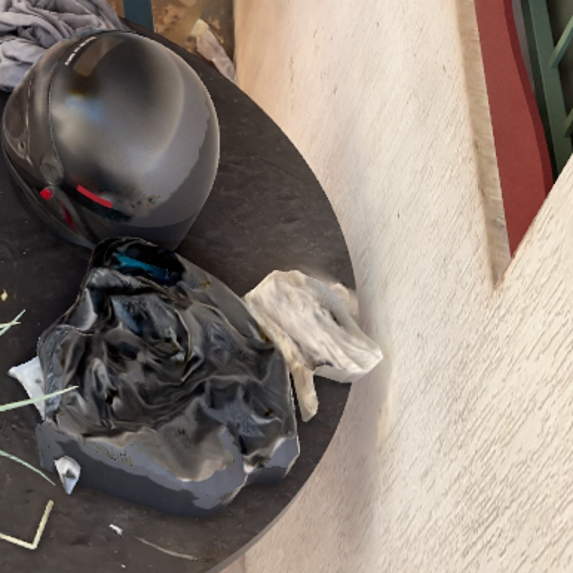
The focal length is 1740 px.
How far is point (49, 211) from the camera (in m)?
2.12
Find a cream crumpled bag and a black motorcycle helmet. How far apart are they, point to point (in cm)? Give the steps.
Cream crumpled bag: pixel (303, 316), depth: about 210.2 cm
Black motorcycle helmet: pixel (150, 155), depth: about 201.4 cm
Offset in the image plane: about 26.5 cm
Depth offset = 210.2 - 201.4 = 8.8 cm
Total distance = sqrt(offset in the image plane^2 + depth offset^2) = sqrt(26.5^2 + 8.8^2) = 27.9 cm
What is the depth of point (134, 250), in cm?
207.8
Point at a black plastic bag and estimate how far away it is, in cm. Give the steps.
Position in the image: (147, 408)
Edge pixels: (51, 325), (289, 469)
Span in pixels = sqrt((289 - 51)^2 + (469 - 325)^2) = 278 px
Actual span: about 31.6 cm
Distance = focal length * actual span / span in pixels = 1740 * 31.6 / 278 = 197.8 cm
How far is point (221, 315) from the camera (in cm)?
205.3
